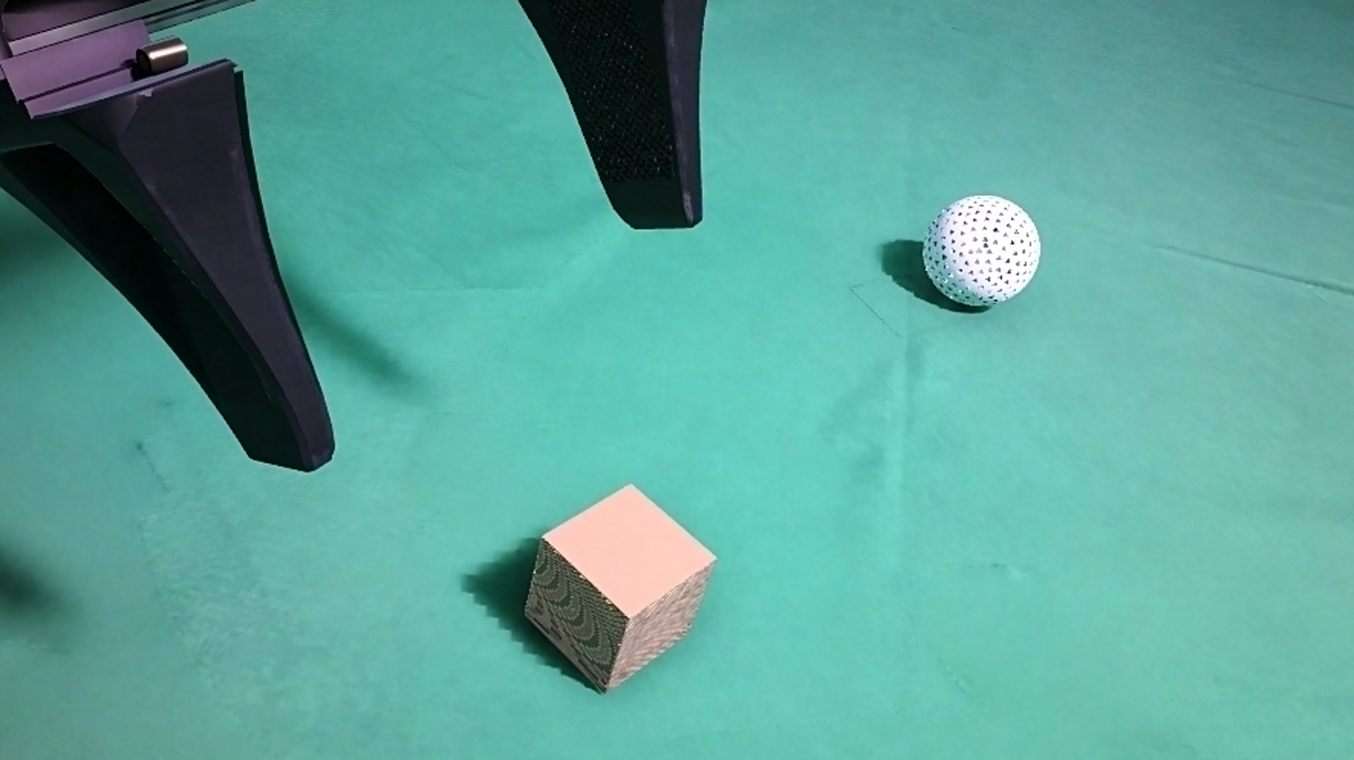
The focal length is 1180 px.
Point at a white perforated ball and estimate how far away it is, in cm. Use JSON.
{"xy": [1002, 291], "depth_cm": 42.2}
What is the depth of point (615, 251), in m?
0.428
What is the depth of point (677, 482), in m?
0.344
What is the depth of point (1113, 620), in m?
0.330
